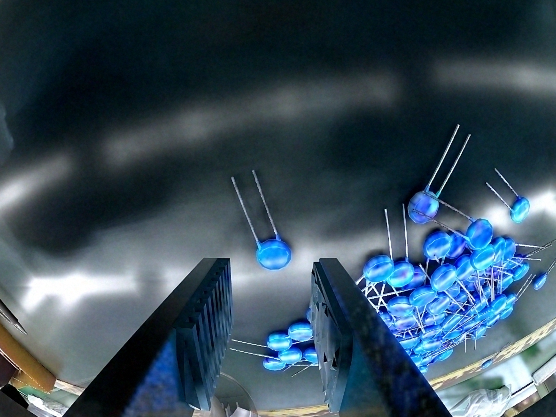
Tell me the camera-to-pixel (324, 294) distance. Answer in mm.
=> 60 millimeters
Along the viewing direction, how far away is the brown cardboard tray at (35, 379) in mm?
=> 175 millimeters
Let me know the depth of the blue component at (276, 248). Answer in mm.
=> 92 millimeters
